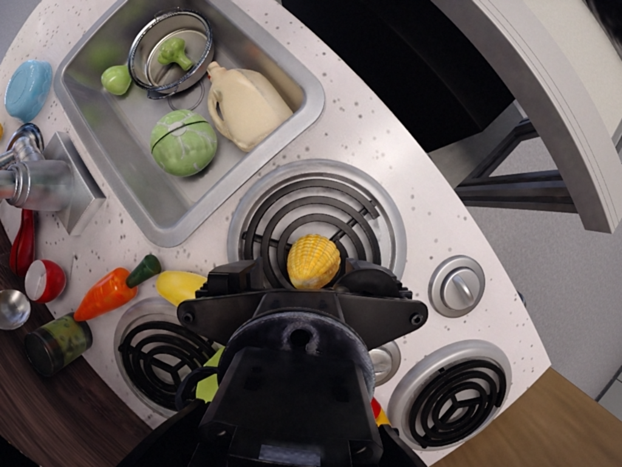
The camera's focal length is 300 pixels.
[request] Which object has the greater depth, the yellow corn seen at x=306, y=267 or the green broccoli seen at x=175, y=50?
[reply] green broccoli
[request] Depth estimate for the cream container seen at x=249, y=96, please. I need it in centimeters. Leave out the unit.
[reply] 24.0
[request] Pixel x=262, y=331 or the green cabbage seen at x=184, y=139: which one is nearer the camera?
[reply] pixel x=262, y=331
[request] What depth would a depth sensor at the camera report for the stove knob seen at x=455, y=294 in centimeters? Leave out the unit.
[reply] 21.8
[request] How far does the camera sit from pixel x=611, y=360 in centimeters? Leave out the unit.
[reply] 85.0
